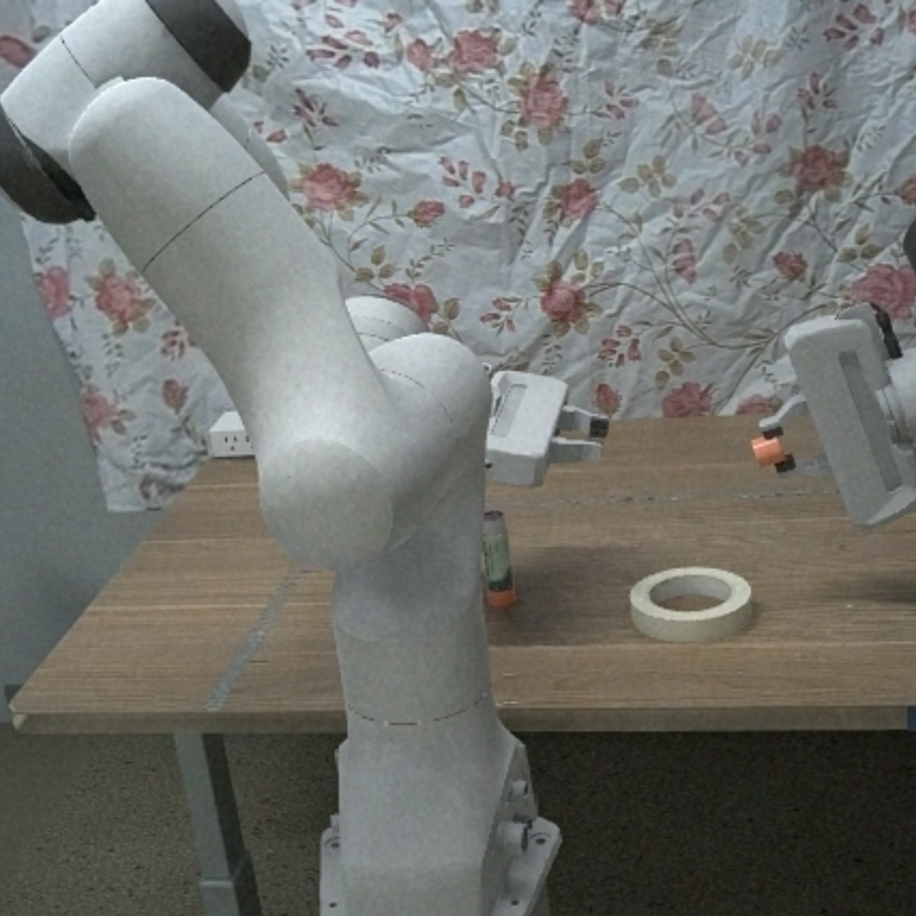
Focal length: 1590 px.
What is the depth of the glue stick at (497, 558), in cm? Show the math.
Actual size ≈ 9.9 cm
Edges: (492, 510), (502, 606)
Apparent size = √((502 − 492)² + (606 − 510)²) = 97 px
Depth = focal length × actual size ÷ apparent size = 1590 × 9.9 ÷ 97 = 162.3 cm
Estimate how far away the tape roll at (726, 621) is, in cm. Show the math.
Actual size ≈ 11.2 cm
Edges: (630, 611), (750, 599)
Apparent size = √((750 − 630)² + (611 − 599)²) = 121 px
Depth = focal length × actual size ÷ apparent size = 1590 × 11.2 ÷ 121 = 147.2 cm
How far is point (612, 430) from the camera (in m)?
2.023
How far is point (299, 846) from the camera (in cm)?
276.3
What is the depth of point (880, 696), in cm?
135.2
